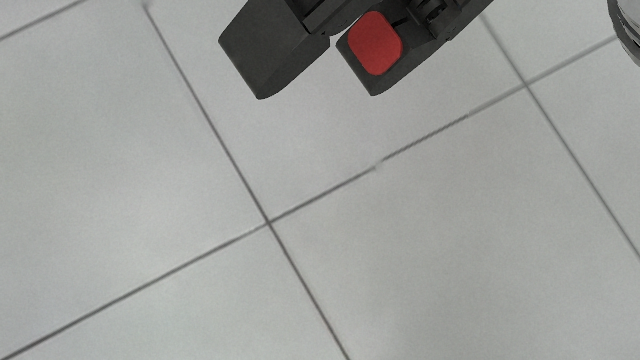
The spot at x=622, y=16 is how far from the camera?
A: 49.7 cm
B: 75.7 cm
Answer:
B
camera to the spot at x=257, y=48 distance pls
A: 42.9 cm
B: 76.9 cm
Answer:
B
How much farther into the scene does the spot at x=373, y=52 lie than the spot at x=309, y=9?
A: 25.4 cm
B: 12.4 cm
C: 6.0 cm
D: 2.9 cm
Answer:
B
